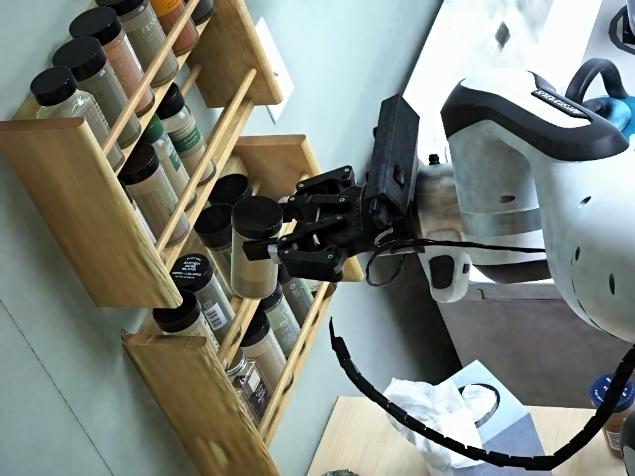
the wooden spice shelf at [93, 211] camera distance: 1.3 meters
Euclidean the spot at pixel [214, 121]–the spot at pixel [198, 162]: 0.2 meters
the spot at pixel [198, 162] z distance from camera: 1.5 meters
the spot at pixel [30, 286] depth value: 1.3 meters
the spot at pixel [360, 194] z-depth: 1.4 meters
